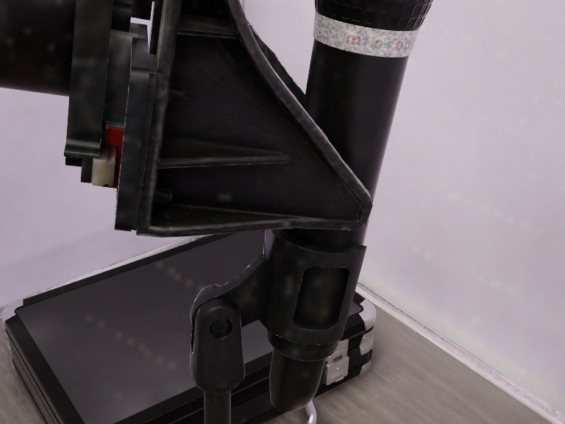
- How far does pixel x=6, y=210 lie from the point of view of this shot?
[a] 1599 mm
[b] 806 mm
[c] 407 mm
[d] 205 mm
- [b]
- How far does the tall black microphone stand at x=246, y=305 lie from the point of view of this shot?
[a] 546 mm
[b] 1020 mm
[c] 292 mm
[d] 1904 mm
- [c]
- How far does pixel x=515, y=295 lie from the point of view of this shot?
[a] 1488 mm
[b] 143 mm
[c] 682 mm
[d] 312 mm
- [c]
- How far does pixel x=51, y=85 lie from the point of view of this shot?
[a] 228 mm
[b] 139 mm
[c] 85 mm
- [a]
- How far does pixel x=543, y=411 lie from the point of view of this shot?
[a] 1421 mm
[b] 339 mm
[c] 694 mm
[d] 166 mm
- [c]
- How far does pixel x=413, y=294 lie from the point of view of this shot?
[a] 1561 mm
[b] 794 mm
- [b]
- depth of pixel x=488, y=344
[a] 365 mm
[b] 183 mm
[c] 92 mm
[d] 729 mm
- [d]
